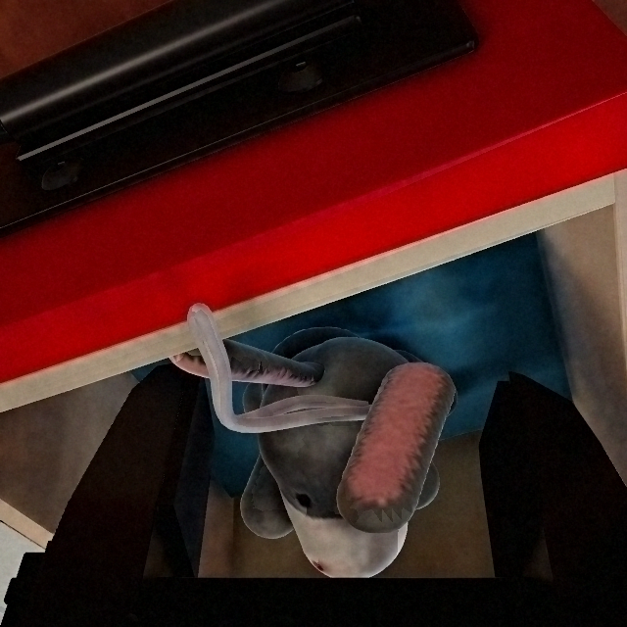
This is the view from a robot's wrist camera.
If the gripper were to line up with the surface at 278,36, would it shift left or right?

Left

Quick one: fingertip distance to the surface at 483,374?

2.2 inches

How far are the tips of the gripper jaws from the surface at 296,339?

0.7 inches

